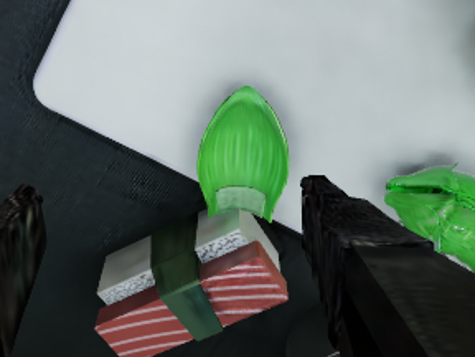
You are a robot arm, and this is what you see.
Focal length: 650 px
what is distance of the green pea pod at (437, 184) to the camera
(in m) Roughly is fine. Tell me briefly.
0.23 meters from the camera.

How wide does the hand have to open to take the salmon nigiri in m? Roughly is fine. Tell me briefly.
About 0.05 meters, judging by the image.

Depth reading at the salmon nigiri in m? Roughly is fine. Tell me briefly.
About 0.24 meters from the camera.

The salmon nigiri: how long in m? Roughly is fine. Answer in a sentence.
That's around 0.08 meters.

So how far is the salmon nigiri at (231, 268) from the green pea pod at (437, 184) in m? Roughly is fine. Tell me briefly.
approx 0.08 meters

